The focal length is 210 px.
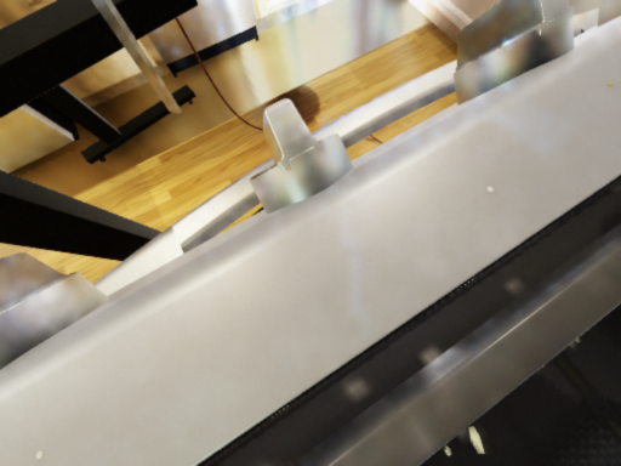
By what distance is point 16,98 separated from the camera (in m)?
0.240

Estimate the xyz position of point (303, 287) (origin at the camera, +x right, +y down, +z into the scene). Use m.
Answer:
(-0.002, 0.017, 0.065)

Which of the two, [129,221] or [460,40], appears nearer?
[460,40]

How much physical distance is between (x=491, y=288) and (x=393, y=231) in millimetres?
46

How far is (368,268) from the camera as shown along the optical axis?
0.216ft

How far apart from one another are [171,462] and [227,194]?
154mm

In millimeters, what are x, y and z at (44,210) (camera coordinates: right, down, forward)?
(-430, -36, 337)

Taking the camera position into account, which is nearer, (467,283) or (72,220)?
(467,283)

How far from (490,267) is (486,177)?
0.111 ft

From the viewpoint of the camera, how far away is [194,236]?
166 mm

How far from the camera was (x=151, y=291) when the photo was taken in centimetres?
6.8

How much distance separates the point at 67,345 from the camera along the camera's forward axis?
0.208 ft

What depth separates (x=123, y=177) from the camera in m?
1.142

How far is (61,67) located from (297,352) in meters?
0.413

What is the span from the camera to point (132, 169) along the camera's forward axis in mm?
1155

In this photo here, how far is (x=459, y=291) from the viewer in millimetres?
77
